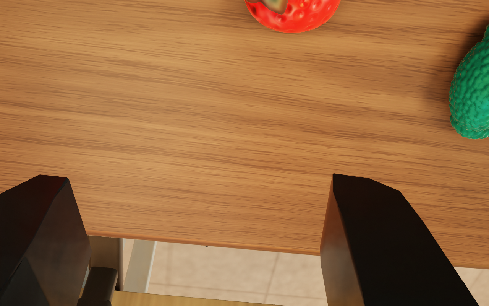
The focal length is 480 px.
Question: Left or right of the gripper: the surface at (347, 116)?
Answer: Right.

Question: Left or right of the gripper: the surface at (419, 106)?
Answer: Right.

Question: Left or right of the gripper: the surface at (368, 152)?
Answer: Right.

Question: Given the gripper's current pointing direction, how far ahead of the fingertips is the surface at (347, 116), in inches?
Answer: Roughly 4.9 in.

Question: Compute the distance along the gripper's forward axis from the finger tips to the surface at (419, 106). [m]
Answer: Roughly 0.125 m.

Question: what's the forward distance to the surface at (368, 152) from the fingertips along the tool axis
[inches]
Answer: Roughly 4.8 in.

